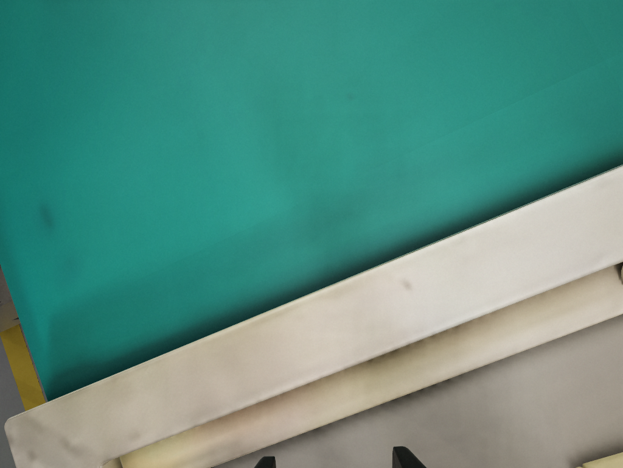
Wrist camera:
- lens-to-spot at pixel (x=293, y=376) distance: 14.7 cm
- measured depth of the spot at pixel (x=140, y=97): 18.7 cm
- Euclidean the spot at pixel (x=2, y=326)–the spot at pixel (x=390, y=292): 100.1 cm
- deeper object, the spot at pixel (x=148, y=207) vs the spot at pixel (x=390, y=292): the spot at pixel (x=148, y=207)
